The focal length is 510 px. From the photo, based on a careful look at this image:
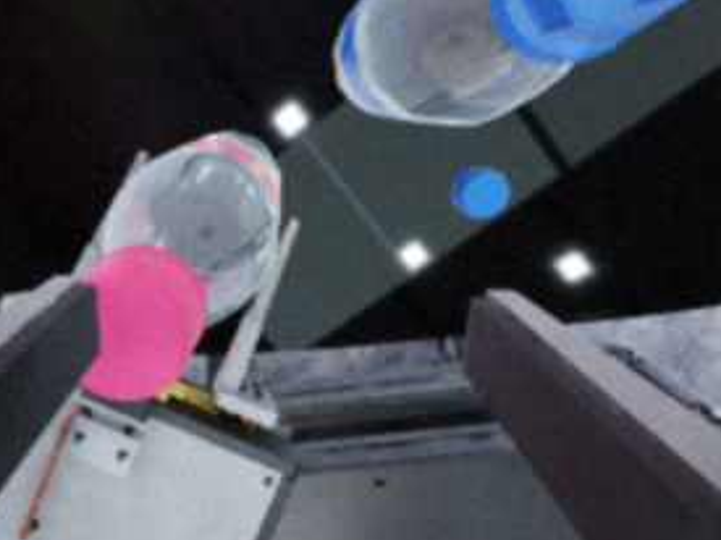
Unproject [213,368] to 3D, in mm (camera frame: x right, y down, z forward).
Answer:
(-194, 127, 630)

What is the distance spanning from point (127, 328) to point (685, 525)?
0.089 meters

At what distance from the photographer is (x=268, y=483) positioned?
203mm

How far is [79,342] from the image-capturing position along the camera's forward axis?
66 millimetres

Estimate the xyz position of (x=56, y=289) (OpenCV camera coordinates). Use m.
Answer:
(-0.045, 0.003, 0.066)

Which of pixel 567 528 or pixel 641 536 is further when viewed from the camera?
pixel 567 528

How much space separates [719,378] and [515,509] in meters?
0.593

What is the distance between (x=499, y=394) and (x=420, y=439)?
0.384 meters

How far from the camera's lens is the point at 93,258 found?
0.191 metres

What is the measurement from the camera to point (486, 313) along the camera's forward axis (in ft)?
0.253

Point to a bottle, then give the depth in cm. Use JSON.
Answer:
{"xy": [559, 1], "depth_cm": 9.6}

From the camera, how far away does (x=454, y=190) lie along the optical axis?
33.6 centimetres

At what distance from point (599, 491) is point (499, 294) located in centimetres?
3.4

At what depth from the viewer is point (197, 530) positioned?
0.195 meters

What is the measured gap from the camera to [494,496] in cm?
42.6

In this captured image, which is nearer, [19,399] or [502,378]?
[19,399]

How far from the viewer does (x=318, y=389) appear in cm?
51.3
